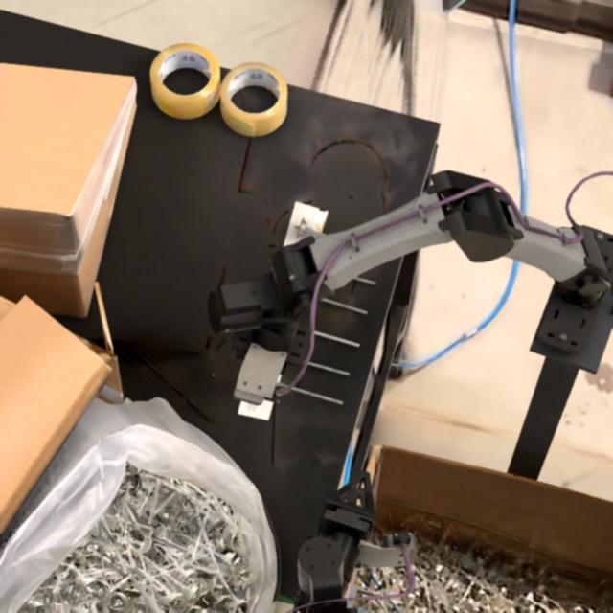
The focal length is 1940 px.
**Question:** Quick one: the surface at 99,56 or the translucent plastic bag at 130,425, which is farther out from the camera?
**Answer:** The surface at 99,56 sits farther back.

**Question:** From this vantage point, how far off is the blue air hose at 523,165 (m)?
**Answer:** Close to 3.98 m.

**Question:** please estimate depth for the yellow tape roll at 256,123
Report lengths in m.
**Answer:** The depth is 2.94 m.

**Question:** The surface at 82,504 closer than the surface at 35,283?
**Answer:** Yes.

